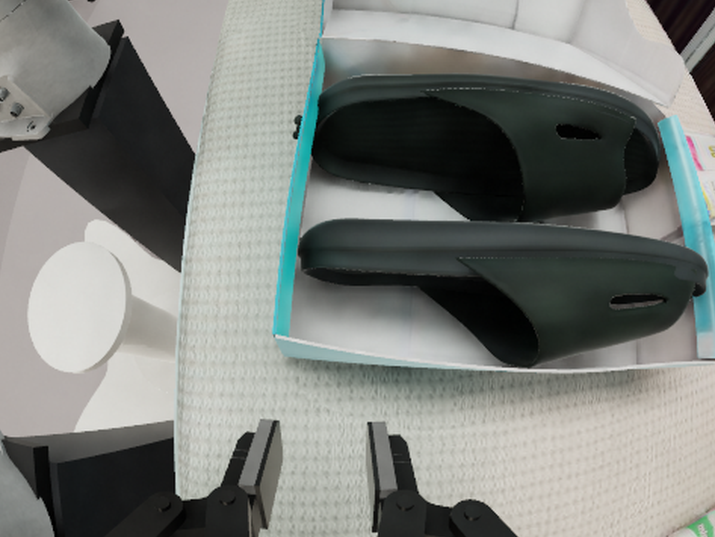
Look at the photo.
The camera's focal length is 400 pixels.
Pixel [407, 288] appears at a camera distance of 306 mm.
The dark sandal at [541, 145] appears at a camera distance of 233 mm.
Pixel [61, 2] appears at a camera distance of 266 mm.
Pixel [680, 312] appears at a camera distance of 201 mm.
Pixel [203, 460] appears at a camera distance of 265 mm.
